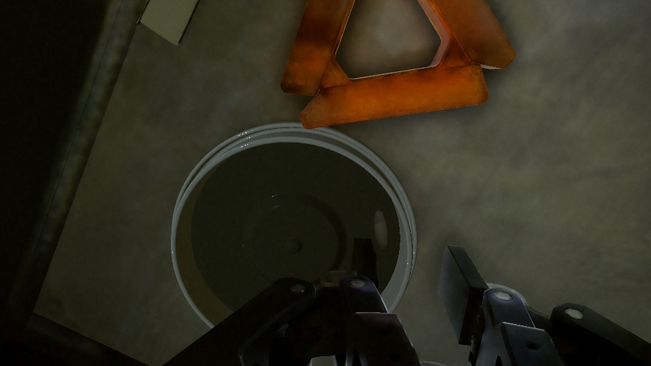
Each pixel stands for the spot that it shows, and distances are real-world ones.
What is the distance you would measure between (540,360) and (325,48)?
0.116 meters

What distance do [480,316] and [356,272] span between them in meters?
0.041

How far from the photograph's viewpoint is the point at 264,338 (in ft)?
0.326

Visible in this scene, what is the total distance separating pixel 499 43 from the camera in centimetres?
14.5

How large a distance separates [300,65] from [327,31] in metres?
0.015

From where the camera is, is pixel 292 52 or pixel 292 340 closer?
pixel 292 340

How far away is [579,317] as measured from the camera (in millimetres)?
114

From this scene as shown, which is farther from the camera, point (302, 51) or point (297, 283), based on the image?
point (302, 51)

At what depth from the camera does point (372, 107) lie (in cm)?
15.1

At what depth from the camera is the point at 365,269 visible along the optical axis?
0.140 m

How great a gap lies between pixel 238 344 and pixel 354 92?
9.7cm

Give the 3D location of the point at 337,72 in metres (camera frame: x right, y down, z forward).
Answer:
(0.004, -0.041, 0.151)

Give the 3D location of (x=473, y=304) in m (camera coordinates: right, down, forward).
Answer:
(0.049, 0.040, 0.132)

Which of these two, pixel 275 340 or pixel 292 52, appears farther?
pixel 292 52

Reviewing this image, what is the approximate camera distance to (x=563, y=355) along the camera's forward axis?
0.384 feet

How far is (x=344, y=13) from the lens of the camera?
144 mm

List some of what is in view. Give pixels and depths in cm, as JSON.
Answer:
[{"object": "orange triangle", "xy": [327, 10], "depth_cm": 14.4}]

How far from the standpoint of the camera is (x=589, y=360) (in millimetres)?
118
